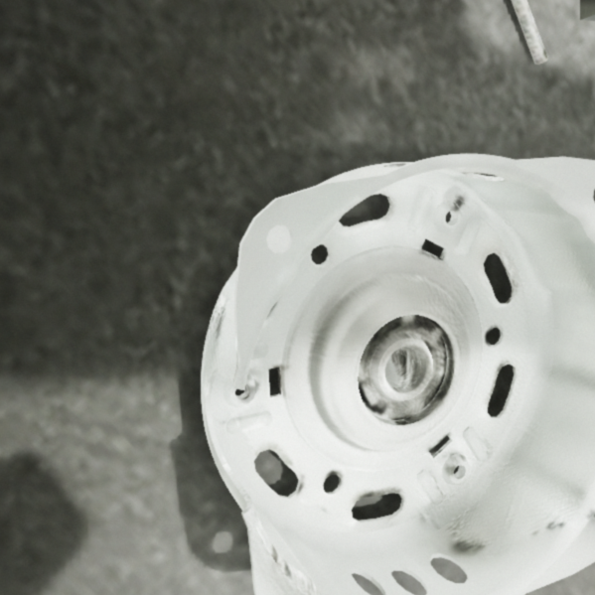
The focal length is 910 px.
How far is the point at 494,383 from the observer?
19.1 cm

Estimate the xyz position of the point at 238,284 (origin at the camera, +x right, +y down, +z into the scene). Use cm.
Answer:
(-0.9, -0.2, 13.5)

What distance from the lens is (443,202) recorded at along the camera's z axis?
0.580 feet

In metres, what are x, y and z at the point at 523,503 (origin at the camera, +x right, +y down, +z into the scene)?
(0.045, 0.040, 0.183)

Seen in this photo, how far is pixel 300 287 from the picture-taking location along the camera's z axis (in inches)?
6.60

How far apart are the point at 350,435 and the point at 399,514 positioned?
0.026m

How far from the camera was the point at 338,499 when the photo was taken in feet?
0.591

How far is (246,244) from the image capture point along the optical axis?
0.134m

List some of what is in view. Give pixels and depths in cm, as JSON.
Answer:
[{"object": "small silver screw", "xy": [532, 36], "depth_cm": 18.3}, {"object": "motor housing", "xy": [379, 404], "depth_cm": 17.3}]

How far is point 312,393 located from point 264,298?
3.9 centimetres

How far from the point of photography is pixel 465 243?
180 mm

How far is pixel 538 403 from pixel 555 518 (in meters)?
0.026

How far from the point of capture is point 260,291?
0.136 metres

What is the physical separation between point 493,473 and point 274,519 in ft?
0.159

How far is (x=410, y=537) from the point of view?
0.614ft
